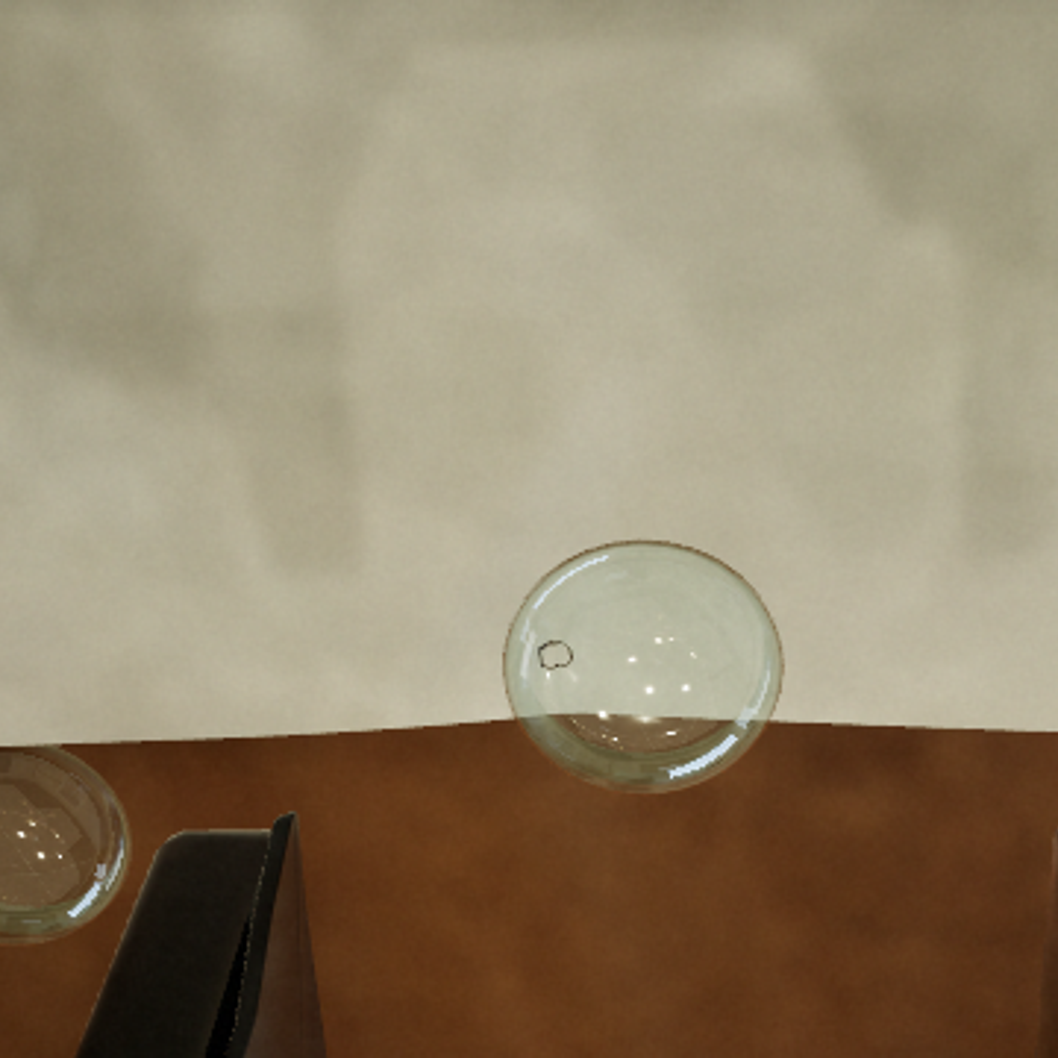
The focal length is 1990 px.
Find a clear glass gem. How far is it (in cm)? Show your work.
Pixel: (697, 668)
Edge pixels: (502, 667), (783, 667)
Size in pixels = 783 − 502 = 281 px
Physical size ≈ 2.0 cm
Depth = focal length × physical size ÷ size in pixels = 1990 × 2.0 ÷ 281 = 14.2 cm
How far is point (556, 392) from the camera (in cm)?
13.4
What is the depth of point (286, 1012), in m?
0.101
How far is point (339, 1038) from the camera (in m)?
0.164
